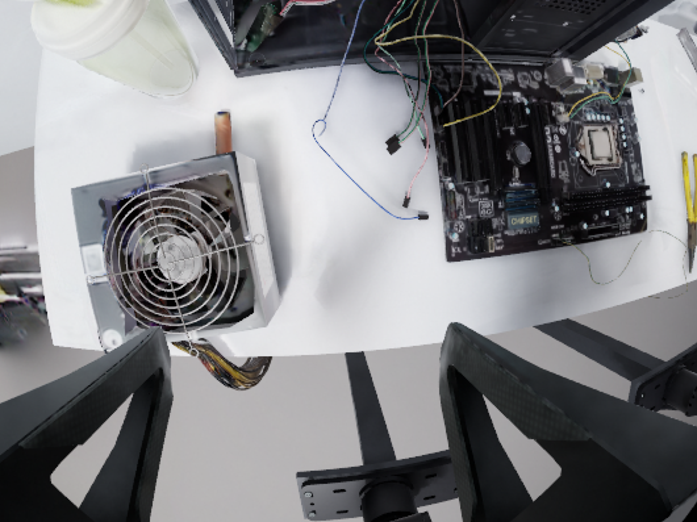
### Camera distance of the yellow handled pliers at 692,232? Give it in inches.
15.2 in

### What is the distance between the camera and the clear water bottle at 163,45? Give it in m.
0.217 m

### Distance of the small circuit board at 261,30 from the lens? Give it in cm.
31.3 cm

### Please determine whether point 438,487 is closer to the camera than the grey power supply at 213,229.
no

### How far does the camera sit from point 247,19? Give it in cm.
31.3 cm

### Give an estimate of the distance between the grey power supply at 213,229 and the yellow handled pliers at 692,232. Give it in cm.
64.9 cm

